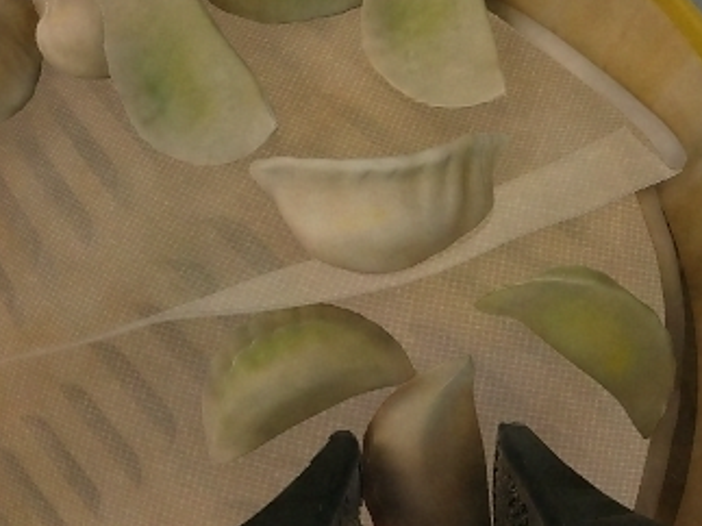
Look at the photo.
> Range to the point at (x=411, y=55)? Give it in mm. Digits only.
122
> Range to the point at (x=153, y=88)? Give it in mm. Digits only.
124
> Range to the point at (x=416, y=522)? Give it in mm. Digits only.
96
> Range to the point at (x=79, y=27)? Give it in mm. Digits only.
122
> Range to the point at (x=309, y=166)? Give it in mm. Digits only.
106
